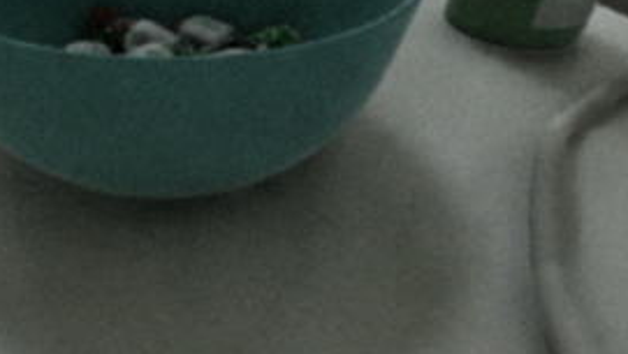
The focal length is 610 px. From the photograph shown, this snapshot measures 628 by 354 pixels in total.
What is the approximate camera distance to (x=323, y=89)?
0.544 ft

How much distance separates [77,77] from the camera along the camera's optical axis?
13.7 centimetres

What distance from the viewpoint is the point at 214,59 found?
0.460 ft

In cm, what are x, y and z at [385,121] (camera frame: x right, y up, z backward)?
(2.6, 2.2, -26.0)

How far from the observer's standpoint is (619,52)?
0.344 meters

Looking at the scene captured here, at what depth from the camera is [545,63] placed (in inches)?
12.71

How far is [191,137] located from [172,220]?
0.046 meters

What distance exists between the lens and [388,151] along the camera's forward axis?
0.797 feet

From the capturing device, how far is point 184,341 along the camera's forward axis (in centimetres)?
15.5

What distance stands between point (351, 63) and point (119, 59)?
62 mm

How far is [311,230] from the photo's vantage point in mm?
199

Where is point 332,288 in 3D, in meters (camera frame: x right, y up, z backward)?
(0.004, -0.032, -0.180)

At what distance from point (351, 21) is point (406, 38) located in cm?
8.2
